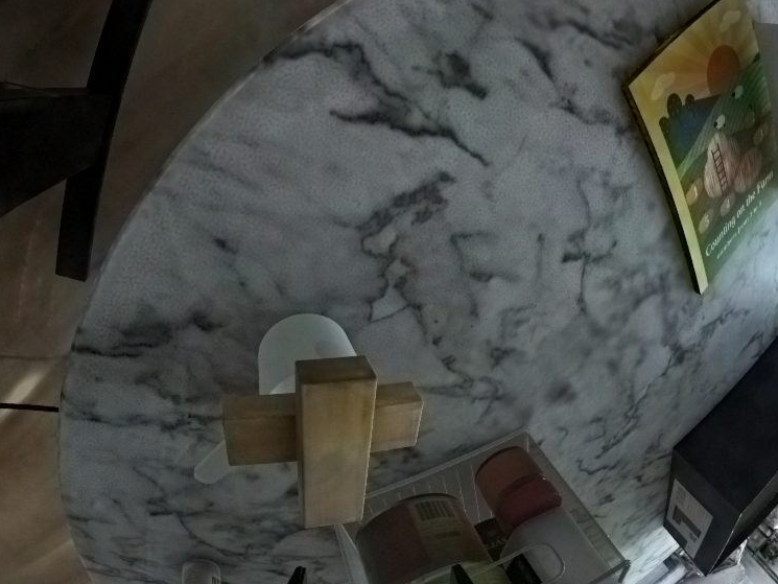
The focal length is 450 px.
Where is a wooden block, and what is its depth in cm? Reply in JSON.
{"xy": [325, 423], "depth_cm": 14.0}
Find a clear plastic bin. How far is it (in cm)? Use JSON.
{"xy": [489, 493], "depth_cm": 24.4}
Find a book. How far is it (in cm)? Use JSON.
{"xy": [714, 164], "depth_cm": 23.8}
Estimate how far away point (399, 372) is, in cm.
23.9
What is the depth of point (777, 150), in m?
0.249
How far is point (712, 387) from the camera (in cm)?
36.9
